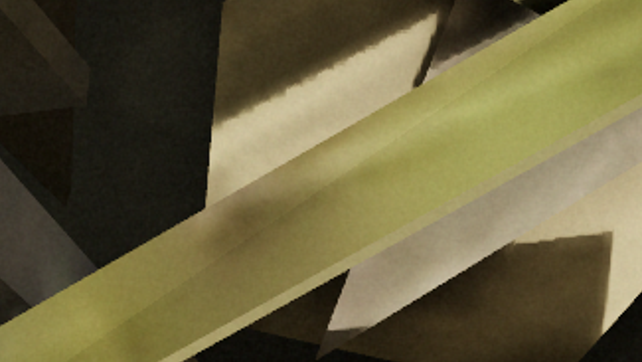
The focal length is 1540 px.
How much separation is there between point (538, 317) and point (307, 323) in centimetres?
2.4

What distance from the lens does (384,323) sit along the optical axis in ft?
0.517

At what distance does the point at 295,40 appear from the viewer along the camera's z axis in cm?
15.9

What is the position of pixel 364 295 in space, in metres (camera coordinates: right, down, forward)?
(0.004, 0.011, 0.152)

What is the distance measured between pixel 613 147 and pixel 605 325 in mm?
19

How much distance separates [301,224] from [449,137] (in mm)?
15

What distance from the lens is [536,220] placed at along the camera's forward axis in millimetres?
148

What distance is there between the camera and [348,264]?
13.3 cm

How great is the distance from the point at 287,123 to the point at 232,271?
0.030m

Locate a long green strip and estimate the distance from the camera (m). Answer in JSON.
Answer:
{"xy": [348, 212], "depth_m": 0.132}

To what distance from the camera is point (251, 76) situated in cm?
16.0

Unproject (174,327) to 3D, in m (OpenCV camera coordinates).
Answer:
(-0.013, 0.013, 0.134)

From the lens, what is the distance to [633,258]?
152 mm

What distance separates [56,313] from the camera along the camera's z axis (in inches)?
5.32

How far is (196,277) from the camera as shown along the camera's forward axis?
0.438ft
